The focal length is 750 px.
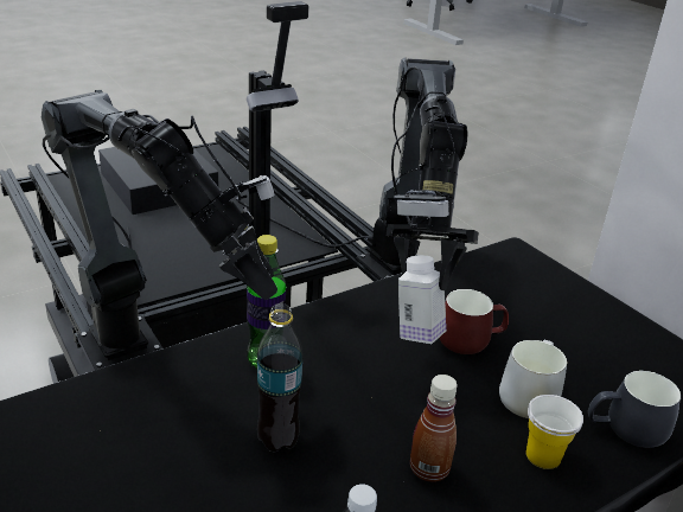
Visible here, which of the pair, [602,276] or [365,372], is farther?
[602,276]

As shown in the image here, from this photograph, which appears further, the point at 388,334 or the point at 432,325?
the point at 388,334

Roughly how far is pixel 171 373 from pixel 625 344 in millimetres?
800

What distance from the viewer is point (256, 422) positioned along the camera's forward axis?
1140 mm

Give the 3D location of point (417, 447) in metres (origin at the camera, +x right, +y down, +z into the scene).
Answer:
(0.104, 0.263, 1.038)

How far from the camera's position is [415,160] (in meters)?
1.487

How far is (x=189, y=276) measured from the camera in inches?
62.43

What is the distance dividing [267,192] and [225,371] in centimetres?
39.3

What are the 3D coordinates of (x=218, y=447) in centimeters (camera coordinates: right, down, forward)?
(-18.0, 28.0, 109.1)

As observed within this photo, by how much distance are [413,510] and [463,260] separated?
2.195ft

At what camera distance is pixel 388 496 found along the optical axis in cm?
103.9

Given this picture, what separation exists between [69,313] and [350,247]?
61.7 cm

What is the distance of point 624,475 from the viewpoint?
43.42 inches

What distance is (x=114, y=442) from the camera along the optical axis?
108.4cm

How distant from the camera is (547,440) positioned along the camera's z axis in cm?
106.4

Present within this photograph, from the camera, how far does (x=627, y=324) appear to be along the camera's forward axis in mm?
1423

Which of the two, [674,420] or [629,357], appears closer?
[674,420]
